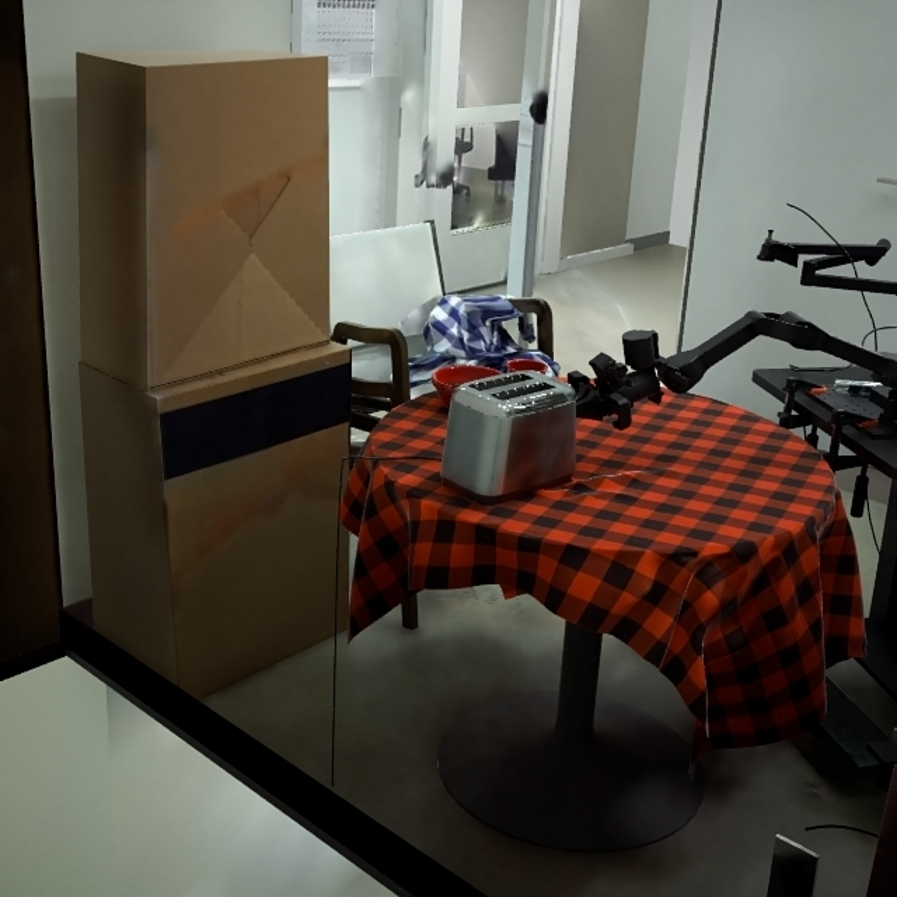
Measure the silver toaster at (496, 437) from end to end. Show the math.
Physical size: about 24.2 cm
Edge pixels: (445, 437), (576, 437)
Size in pixels = 576 - 445 = 131 px
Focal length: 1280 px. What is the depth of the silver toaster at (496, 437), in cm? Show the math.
Depth = focal length * physical size / size in pixels = 1280 * 24.2 / 131 = 236.5 cm
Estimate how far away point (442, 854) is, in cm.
252.1
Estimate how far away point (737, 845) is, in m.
2.59
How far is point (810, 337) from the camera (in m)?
2.46
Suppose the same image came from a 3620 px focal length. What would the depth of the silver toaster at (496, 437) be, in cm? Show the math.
Depth = focal length * physical size / size in pixels = 3620 * 24.2 / 131 = 668.7 cm
